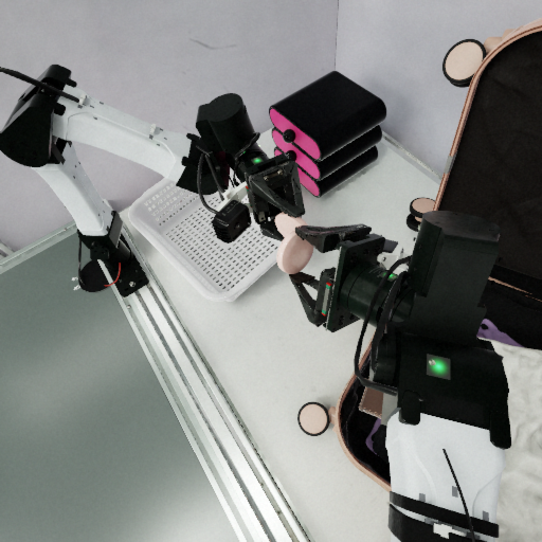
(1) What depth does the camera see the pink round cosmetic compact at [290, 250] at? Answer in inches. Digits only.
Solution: 16.9
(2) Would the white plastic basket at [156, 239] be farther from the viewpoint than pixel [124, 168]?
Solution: No
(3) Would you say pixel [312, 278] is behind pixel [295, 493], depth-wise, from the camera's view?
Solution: No
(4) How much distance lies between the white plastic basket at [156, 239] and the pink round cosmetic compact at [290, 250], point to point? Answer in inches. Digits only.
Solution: 17.3
